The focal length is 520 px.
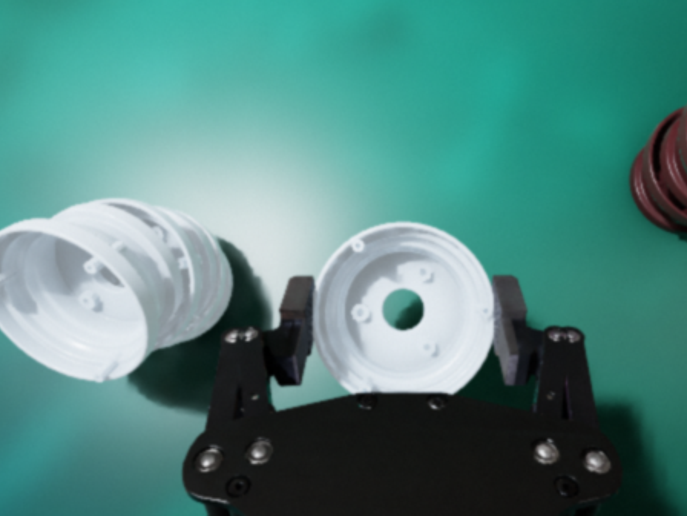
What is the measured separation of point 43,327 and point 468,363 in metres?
0.152

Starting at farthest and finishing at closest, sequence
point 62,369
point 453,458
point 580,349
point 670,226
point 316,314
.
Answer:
1. point 670,226
2. point 62,369
3. point 316,314
4. point 580,349
5. point 453,458

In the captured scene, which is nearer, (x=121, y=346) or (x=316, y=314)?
(x=316, y=314)

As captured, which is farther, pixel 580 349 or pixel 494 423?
pixel 580 349

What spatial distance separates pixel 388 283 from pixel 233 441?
0.295ft

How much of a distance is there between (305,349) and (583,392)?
3.11 inches

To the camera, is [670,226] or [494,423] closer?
[494,423]

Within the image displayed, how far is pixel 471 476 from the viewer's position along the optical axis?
0.101 metres

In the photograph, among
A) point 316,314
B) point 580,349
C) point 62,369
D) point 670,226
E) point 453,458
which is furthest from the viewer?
point 670,226

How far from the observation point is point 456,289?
0.186m

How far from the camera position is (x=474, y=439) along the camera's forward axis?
109 mm

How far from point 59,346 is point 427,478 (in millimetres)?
153

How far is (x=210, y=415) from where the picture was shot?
12.5 cm

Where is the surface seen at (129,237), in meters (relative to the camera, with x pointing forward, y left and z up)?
(0.184, 0.071, 0.007)

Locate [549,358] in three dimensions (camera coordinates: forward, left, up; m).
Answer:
(0.131, -0.054, -0.026)

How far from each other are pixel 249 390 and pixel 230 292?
12.1 centimetres

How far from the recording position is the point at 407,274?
0.188 metres

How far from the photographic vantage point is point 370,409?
11.8cm

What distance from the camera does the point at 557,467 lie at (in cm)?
10.1

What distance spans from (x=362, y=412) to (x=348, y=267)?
6.8 centimetres

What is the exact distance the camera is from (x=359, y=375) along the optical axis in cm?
17.4

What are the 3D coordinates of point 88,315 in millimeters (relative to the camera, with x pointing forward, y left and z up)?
(209, 96, -22)

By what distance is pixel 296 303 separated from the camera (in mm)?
158
